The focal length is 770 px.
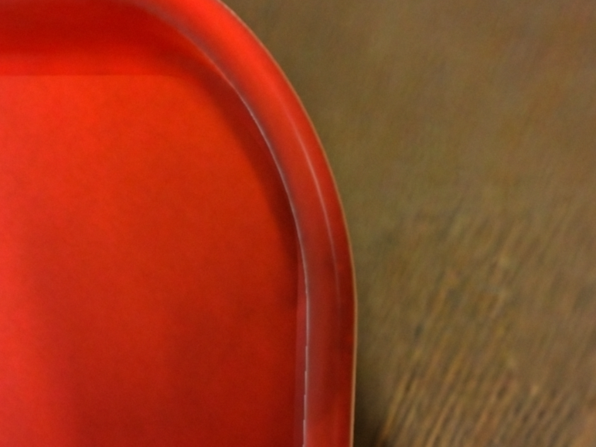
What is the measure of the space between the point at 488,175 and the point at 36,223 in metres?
0.088

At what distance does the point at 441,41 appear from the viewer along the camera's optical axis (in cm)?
15.0

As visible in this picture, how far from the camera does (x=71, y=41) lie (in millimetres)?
133

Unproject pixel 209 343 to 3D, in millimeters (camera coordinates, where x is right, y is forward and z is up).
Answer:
(-14, 127, -20)

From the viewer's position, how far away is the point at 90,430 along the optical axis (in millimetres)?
147

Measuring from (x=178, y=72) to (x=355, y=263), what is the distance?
61 millimetres

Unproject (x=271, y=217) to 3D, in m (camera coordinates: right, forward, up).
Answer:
(-0.004, 0.117, 0.001)

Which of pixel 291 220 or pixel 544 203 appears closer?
pixel 291 220

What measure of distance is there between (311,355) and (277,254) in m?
0.025

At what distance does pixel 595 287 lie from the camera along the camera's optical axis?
0.450 feet

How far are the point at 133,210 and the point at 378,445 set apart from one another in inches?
2.99

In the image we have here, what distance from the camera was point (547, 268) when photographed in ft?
0.466

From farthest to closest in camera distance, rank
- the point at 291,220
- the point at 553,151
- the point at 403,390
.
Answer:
the point at 403,390, the point at 553,151, the point at 291,220

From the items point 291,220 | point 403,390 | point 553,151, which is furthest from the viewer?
point 403,390

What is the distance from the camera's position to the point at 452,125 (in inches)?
5.92

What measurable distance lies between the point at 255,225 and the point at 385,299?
53mm

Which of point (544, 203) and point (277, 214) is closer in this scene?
point (277, 214)

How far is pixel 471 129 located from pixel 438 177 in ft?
0.038

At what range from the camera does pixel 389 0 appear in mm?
156

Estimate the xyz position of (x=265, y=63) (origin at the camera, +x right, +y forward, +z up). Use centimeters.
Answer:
(-0.4, 9.7, 2.0)

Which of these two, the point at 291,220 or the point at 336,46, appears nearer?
the point at 291,220

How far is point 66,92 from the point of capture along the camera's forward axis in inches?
5.58

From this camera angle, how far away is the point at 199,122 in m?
0.124
